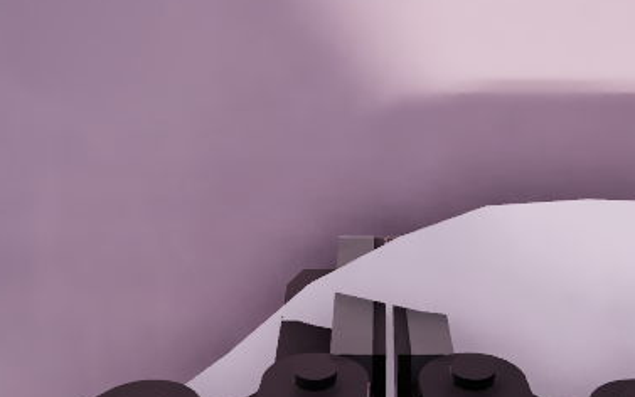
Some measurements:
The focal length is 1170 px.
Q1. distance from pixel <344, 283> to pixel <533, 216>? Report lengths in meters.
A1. ~0.026 m

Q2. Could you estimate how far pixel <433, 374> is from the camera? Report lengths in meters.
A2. Somewhere near 0.130 m.

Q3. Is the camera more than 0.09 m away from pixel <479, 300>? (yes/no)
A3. Yes

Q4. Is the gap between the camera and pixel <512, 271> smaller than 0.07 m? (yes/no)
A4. No

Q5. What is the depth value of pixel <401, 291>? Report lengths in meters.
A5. 0.148 m or so.

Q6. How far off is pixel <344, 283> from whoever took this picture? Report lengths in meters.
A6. 0.151 m or so.

